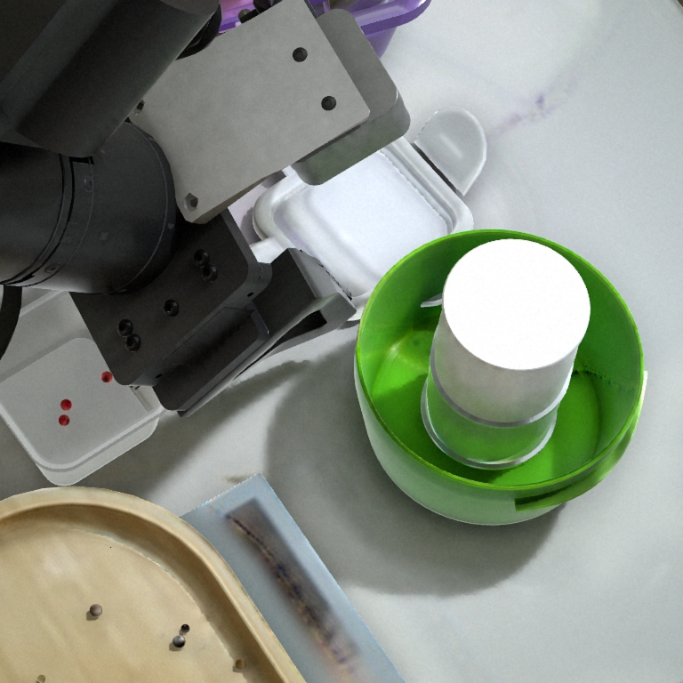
What is the distance between the camera and the point at x=262, y=511? Answer: Roughly 87.4 centimeters.
depth check: the point at x=253, y=339 beyond the point at x=362, y=184? True or false? Answer: False.
Range to the white cylinder at x=494, y=349? Answer: Roughly 82.7 centimeters.
Estimate depth: the point at x=123, y=555. Answer: Roughly 85.7 centimeters.
In this picture, how far from the camera is the point at x=79, y=83? Answer: Roughly 72.9 centimeters.
Looking at this photo, what's the depth of the point at x=443, y=161? Answer: Roughly 95.7 centimeters.
How far is the white cylinder at x=494, y=349 from the point at x=79, y=83? Answer: Roughly 17.5 centimeters.
